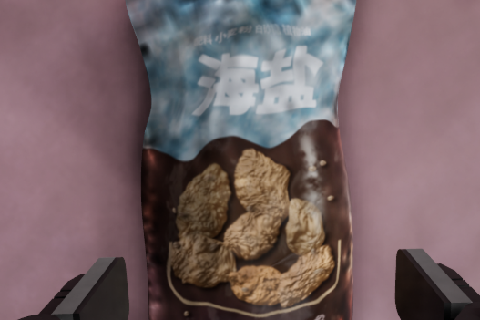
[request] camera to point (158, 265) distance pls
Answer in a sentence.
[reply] Point (158, 265) sits 7.6 inches from the camera.
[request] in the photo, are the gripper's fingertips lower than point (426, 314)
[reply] No.
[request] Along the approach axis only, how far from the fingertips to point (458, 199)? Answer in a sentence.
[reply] The approach depth from the fingertips to point (458, 199) is about 2.3 inches.
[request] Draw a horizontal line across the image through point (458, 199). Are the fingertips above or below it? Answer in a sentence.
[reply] In the image, the fingertips are below point (458, 199).
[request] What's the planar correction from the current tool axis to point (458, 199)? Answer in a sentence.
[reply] Getting the TCP in line with point (458, 199) takes 3.5 inches right and 0.4 inches up.
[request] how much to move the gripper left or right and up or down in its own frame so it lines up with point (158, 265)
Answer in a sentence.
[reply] The in-plane displacement from the gripper axis to point (158, 265) amounts to 1.7 inches left and 0.6 inches down.
